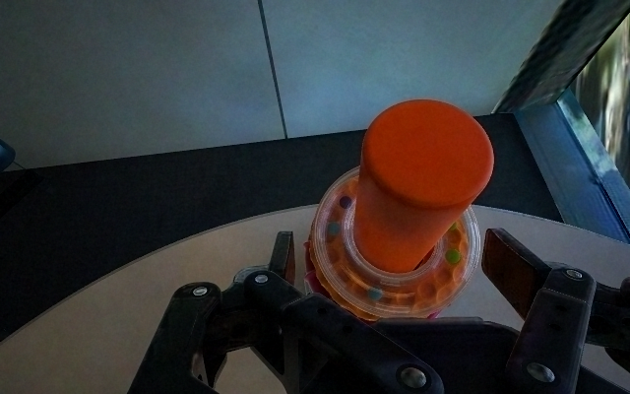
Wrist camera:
(1) Tell me the distance between the camera and the orange stand at [415, 137].
A) 0.479 metres B) 0.109 metres C) 0.228 metres
Solution: B) 0.109 metres
(2) I'm checking: the point at [46, 376] further than 0.41 metres from the camera?
A) No B) Yes
Solution: A) No
(3) Tell which is farther away: the point at [182, 282] or the point at [465, 136].
A) the point at [182, 282] B) the point at [465, 136]
Solution: A) the point at [182, 282]
(4) So how far away from us is the point at [214, 385] in this picture?
A) 0.215 metres B) 0.103 metres
Solution: B) 0.103 metres
